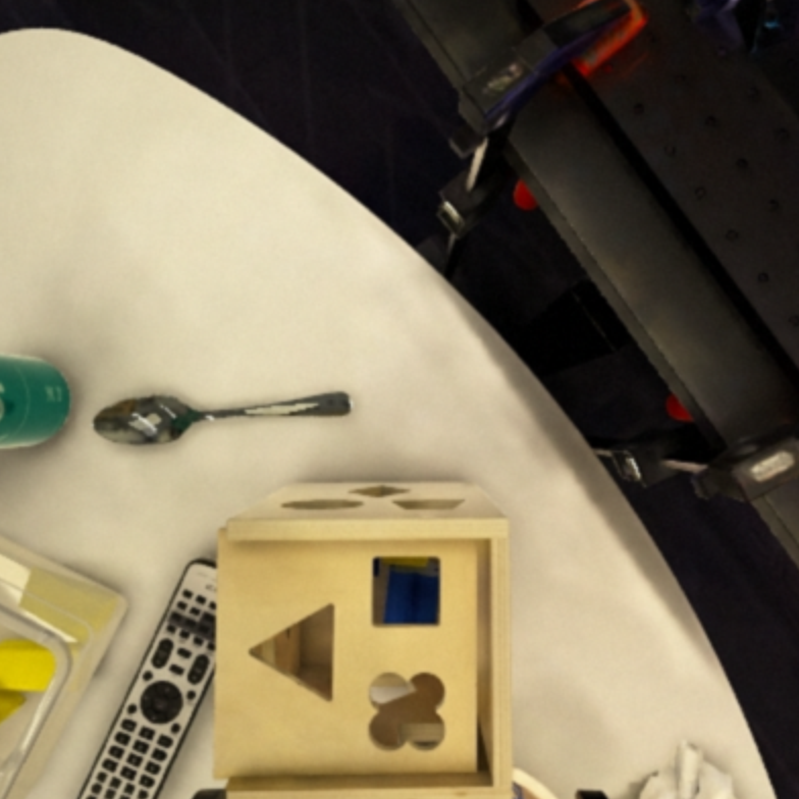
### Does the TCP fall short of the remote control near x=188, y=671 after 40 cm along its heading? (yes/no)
No.

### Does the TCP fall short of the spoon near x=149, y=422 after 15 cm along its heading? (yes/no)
Yes.

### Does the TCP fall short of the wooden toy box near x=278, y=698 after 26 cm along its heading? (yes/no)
No.

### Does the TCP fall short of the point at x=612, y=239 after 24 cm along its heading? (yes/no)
No.

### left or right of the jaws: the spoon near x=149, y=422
Left.

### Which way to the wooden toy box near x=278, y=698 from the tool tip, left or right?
Left for the wooden toy box near x=278, y=698.

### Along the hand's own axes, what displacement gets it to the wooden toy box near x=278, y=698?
It's 6.7 cm to the left, 4.0 cm down and 12.9 cm forward in the gripper's frame.

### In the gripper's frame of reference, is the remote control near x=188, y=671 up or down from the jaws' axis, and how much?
The gripper's vertical error to the remote control near x=188, y=671, expressed in its own frame, is 7.5 cm down.

